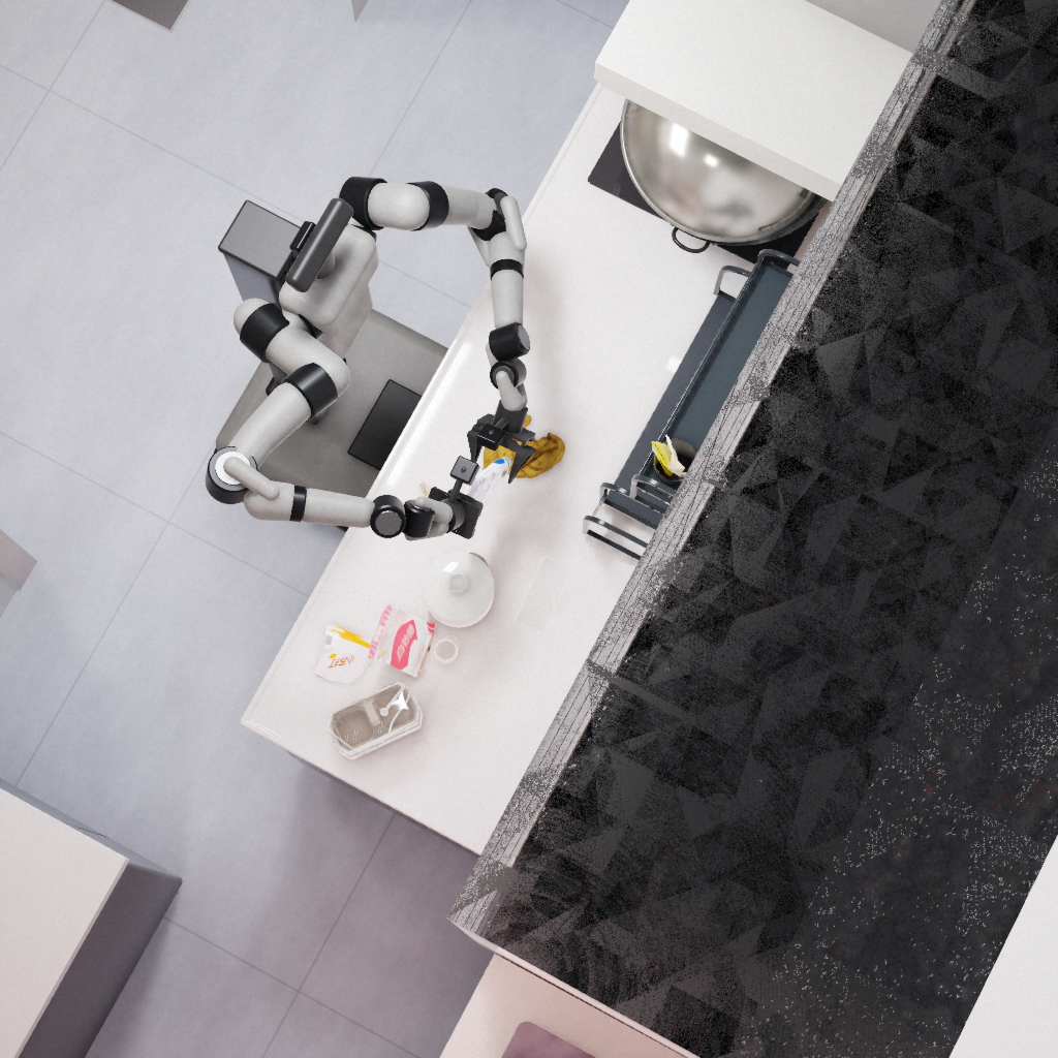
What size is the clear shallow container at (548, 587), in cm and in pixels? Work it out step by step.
Actual span ≈ 14.3 cm
Endpoints: (532, 628), (563, 562)
Apparent span = √((563 − 532)² + (628 − 562)²) = 73 px
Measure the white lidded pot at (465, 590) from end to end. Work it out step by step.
Actual span ≈ 13.9 cm
Endpoints: (457, 551), (457, 623)
Apparent span = 623 − 551 = 72 px
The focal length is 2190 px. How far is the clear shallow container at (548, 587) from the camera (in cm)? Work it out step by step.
Depth = focal length × actual span / apparent span = 2190 × 14.3 / 73 = 429.0 cm
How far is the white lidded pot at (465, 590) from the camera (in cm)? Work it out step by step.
Depth = focal length × actual span / apparent span = 2190 × 13.9 / 72 = 422.8 cm
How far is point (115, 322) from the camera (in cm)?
525.9
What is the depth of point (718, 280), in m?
4.31
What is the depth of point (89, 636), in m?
5.11
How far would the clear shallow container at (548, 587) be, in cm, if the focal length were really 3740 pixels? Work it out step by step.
Depth = focal length × actual span / apparent span = 3740 × 14.3 / 73 = 732.6 cm
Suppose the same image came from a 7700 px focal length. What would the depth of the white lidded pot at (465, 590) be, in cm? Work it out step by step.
Depth = focal length × actual span / apparent span = 7700 × 13.9 / 72 = 1486.5 cm
